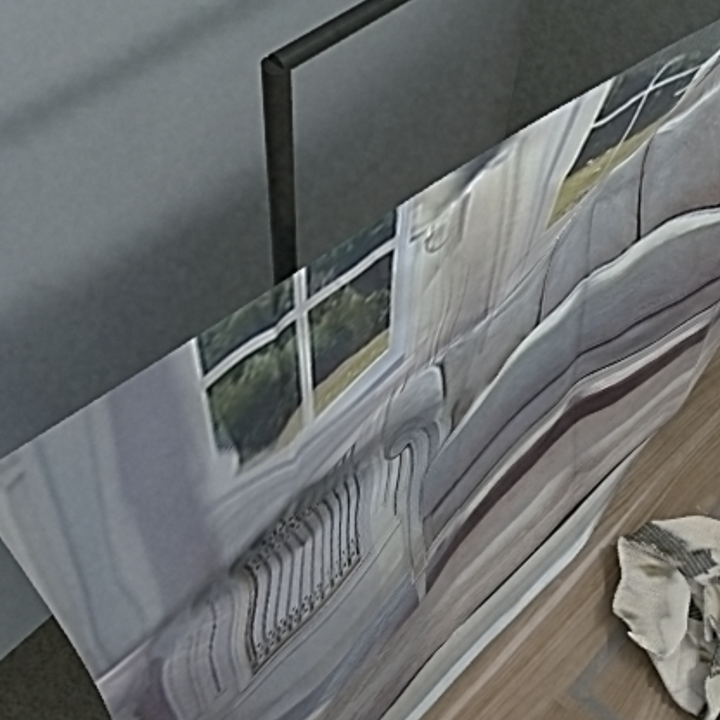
- point <314, 194> camera distance: 2.28 m
- point <293, 558> camera distance: 0.91 m
- point <26, 167> camera distance: 1.67 m
- point <78, 672> camera distance: 2.30 m
- point <300, 78> camera distance: 2.04 m
- point <502, 96> camera distance: 2.70 m
- depth to point <447, 527>: 1.20 m
